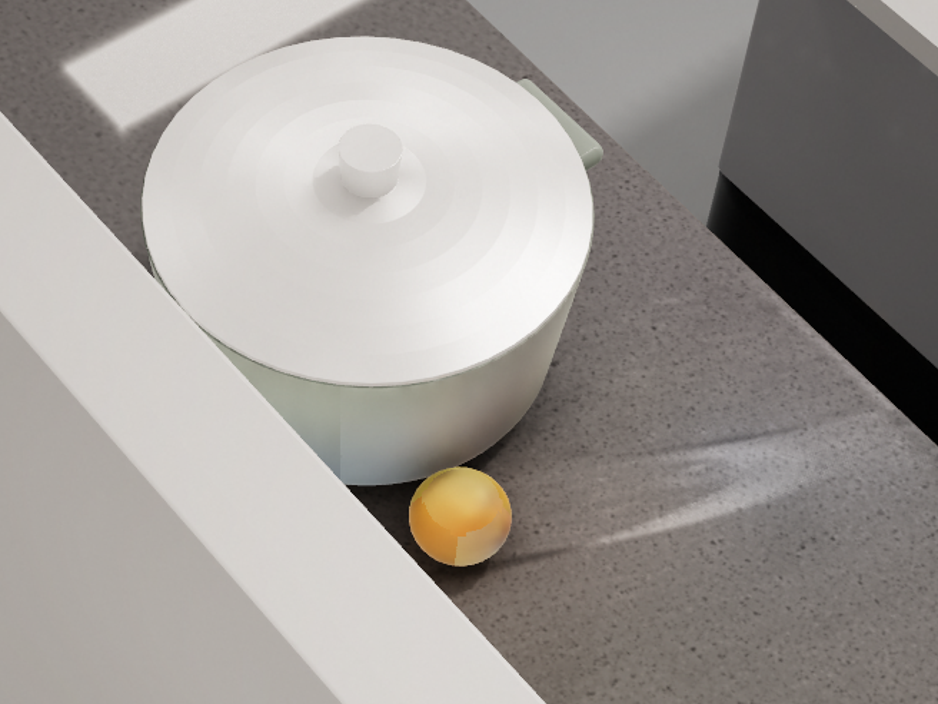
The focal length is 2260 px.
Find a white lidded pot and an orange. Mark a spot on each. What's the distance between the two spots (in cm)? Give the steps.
White lidded pot: at (433, 183), depth ≈ 128.1 cm
Orange: at (459, 533), depth ≈ 129.0 cm
Difference in the image plane ≈ 19.8 cm
Depth difference = 129.0 − 128.1 = 0.9 cm
Total distance = √(difference in the image plane² + depth difference²) = √(19.8² + 0.9²) = 19.8 cm
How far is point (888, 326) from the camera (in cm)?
218.5
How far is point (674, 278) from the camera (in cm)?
145.2
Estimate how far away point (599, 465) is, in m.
1.370
